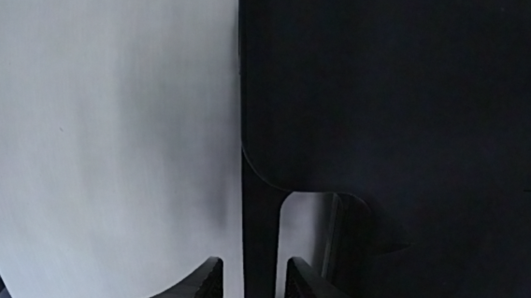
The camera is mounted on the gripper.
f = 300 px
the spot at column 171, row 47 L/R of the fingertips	left
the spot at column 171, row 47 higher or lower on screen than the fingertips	higher
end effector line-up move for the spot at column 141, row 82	5.3 cm to the left; 8.3 cm up
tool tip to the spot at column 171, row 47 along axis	1.8 cm
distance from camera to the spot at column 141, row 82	12.6 cm
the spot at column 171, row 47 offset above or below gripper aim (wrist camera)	9.8 cm up
